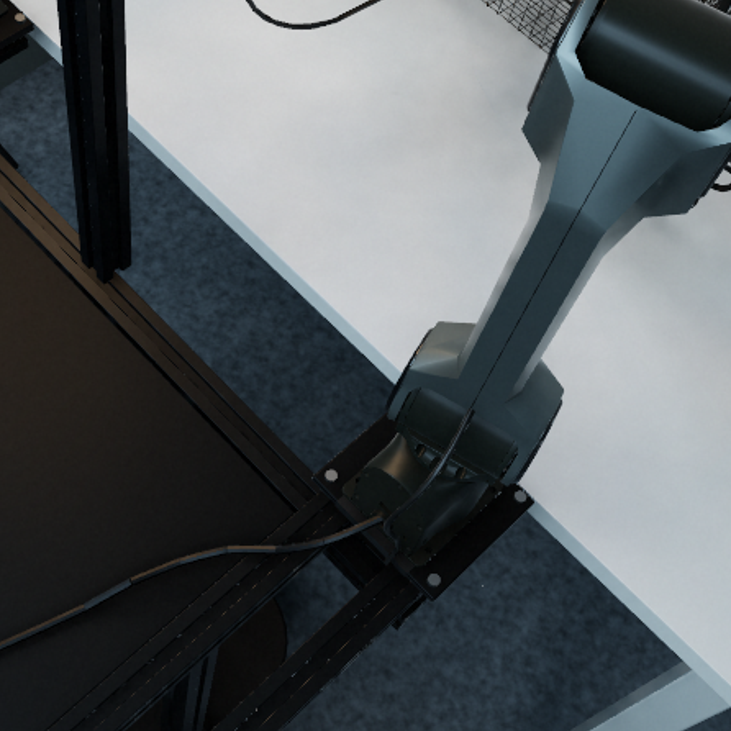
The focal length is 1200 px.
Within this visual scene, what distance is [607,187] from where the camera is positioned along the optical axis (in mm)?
561

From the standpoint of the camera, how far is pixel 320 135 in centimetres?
105.0

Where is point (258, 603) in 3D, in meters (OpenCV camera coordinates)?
(-0.077, 0.167, 0.848)

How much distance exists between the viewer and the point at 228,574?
847 mm

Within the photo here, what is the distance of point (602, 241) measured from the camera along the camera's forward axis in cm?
57.7

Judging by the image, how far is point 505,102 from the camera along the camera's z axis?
43.26 inches

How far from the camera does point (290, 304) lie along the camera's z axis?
183.4 cm

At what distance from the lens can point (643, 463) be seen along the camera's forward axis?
952 millimetres

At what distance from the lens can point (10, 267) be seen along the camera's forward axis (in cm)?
95.6

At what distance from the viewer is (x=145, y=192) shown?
74.22 inches

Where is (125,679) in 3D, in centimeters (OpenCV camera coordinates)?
(-16.2, 21.0, 80.3)

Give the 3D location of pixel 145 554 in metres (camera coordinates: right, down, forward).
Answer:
(-0.161, 0.137, 0.868)
